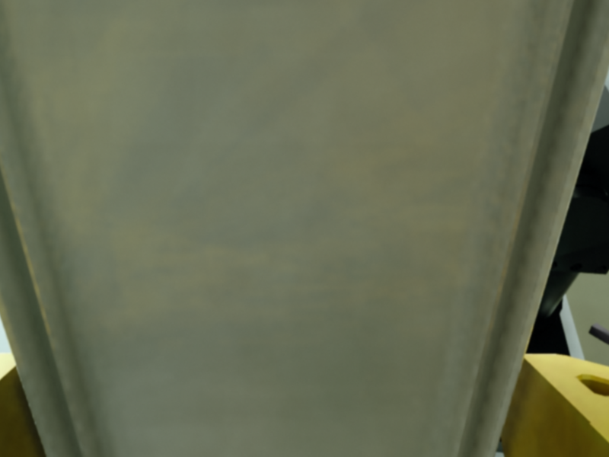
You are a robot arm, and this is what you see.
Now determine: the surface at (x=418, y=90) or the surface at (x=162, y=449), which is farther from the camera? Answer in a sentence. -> Checking the surface at (x=418, y=90) against the surface at (x=162, y=449), the farther from the camera turns out to be the surface at (x=162, y=449).
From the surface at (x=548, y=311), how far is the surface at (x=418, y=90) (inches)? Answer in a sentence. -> As the crow flies, the surface at (x=548, y=311) to the surface at (x=418, y=90) is 15.3 in.
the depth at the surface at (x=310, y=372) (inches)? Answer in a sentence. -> The camera sees the surface at (x=310, y=372) at a depth of 3.7 in.
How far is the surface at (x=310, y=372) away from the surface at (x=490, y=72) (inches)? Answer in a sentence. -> The straight-line distance between the surface at (x=310, y=372) and the surface at (x=490, y=72) is 1.7 in.
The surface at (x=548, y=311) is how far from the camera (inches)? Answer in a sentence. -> The surface at (x=548, y=311) sits 17.1 in from the camera.
